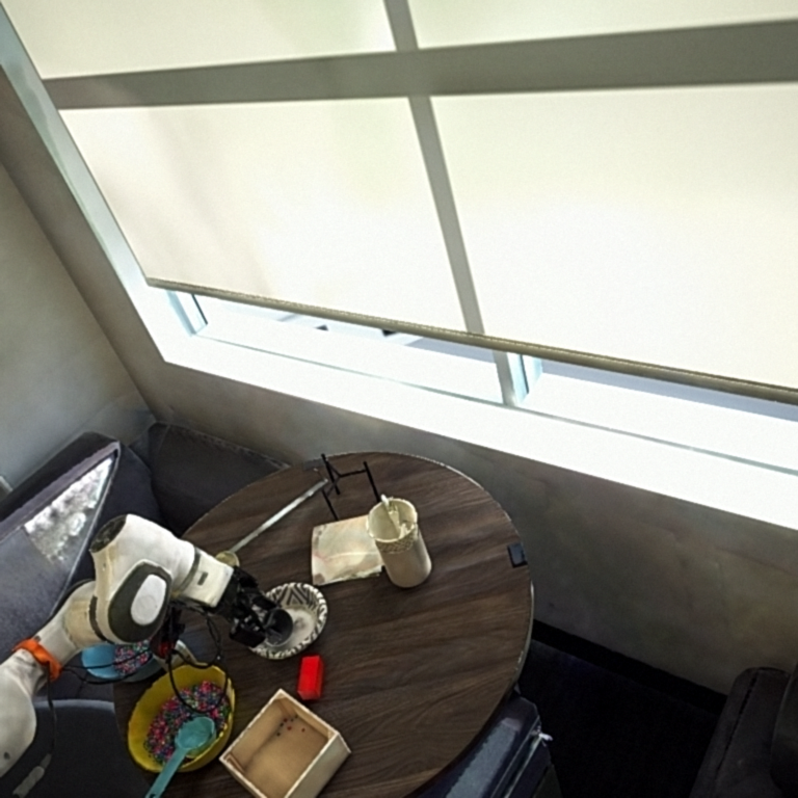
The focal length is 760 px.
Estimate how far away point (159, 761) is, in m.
1.18
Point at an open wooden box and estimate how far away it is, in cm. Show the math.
Location: (273, 757)
Edges: (249, 723), (323, 787)
Size in the image = √((323 - 249)² + (787 - 723)²) = 98 px
Physical size ≈ 14.5 cm
Depth = focal length × physical size / size in the image = 760 × 14.5 / 98 = 112.4 cm
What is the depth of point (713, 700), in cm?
201.7
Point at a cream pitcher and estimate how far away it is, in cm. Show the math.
Location: (416, 556)
Edges: (385, 567), (426, 551)
Size in the image = √((426 - 385)² + (567 - 551)²) = 44 px
Physical size ≈ 7.8 cm
Depth = focal length × physical size / size in the image = 760 × 7.8 / 44 = 134.7 cm
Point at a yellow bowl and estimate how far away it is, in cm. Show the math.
Location: (149, 703)
Edges: (142, 767), (156, 680)
Size in the image = √((156 - 142)² + (767 - 680)²) = 88 px
Physical size ≈ 14.1 cm
Depth = focal length × physical size / size in the image = 760 × 14.1 / 88 = 121.8 cm
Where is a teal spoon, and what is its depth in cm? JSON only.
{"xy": [194, 729], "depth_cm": 119.6}
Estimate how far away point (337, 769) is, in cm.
112.8
